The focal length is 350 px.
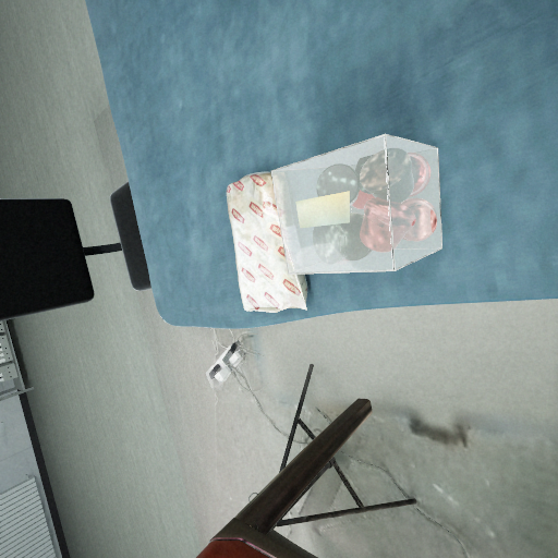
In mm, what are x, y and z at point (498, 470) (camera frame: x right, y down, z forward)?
(628, 547, 998)

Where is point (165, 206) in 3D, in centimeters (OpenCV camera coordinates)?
(-17.1, -10.9, 52.5)

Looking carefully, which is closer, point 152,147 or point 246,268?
point 246,268

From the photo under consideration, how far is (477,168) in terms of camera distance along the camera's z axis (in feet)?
0.85

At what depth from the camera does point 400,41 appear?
0.912 feet

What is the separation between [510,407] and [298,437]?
841 millimetres

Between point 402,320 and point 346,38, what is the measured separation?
92.7cm

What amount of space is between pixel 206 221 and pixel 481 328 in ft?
2.77

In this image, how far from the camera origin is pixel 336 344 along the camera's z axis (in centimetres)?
128.1

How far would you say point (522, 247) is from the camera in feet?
0.82

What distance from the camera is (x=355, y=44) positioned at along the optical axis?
30.1 centimetres

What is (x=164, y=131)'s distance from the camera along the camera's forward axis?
0.49 m

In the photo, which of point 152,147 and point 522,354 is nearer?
point 152,147

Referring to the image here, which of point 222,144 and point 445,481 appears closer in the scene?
point 222,144

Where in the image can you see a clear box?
(399,199)

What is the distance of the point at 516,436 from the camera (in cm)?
95.4

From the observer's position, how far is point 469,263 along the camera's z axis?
0.903 ft

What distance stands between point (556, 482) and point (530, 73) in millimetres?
1105
